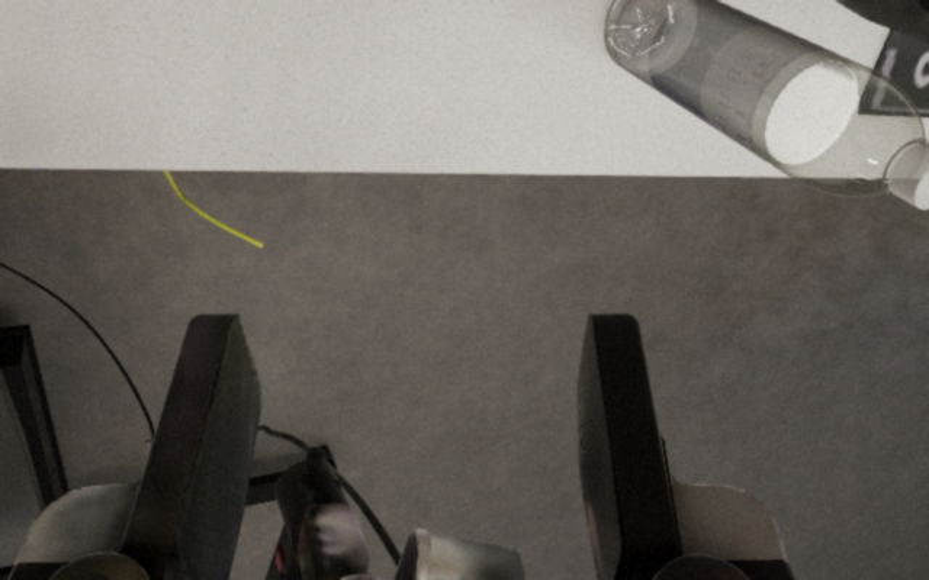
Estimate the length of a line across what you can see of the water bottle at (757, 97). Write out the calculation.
Physical size ≈ 7.1 cm
Edges: (735, 142), (790, 32)
Size in pixels = sqrt((790 - 735)^2 + (142 - 32)^2) = 123 px
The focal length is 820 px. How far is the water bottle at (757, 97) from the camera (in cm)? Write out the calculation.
Distance = focal length * physical size / size in pixels = 820 * 7.1 / 123 = 47.3 cm
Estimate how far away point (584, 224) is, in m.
1.868
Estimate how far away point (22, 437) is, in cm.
70.7
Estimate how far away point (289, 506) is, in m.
0.384
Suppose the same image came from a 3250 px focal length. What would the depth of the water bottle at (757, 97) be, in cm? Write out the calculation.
Distance = focal length * physical size / size in pixels = 3250 * 7.1 / 123 = 187.6 cm
